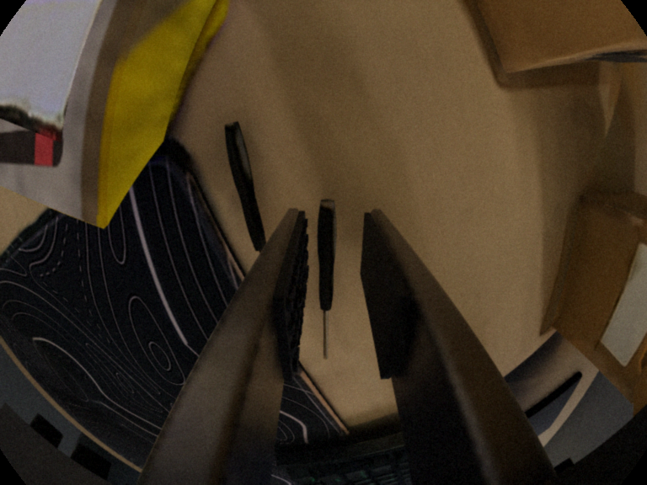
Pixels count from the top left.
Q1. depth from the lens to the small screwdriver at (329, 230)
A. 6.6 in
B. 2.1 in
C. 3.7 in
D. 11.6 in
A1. C.

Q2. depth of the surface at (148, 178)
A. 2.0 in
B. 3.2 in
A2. B.

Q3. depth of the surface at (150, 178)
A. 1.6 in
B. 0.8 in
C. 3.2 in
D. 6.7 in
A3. C.

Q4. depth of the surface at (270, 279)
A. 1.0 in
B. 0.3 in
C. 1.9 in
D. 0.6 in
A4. C.

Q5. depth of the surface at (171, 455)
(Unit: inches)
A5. 0.6 in

